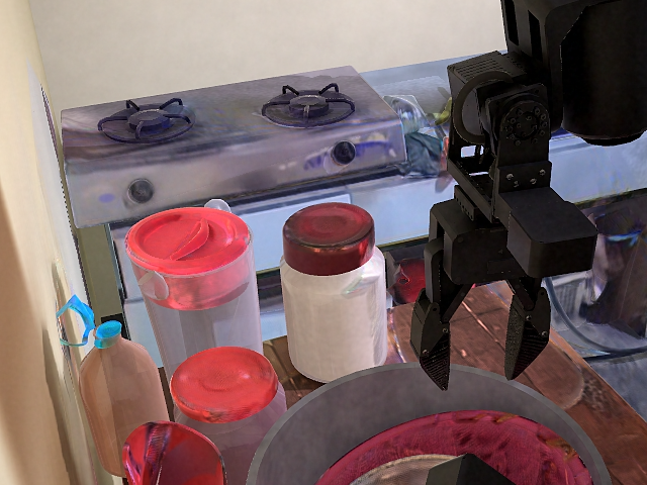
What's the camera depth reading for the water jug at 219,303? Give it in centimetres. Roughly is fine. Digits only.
92
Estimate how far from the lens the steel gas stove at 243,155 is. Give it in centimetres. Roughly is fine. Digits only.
182
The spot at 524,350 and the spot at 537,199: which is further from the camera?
spot at 524,350
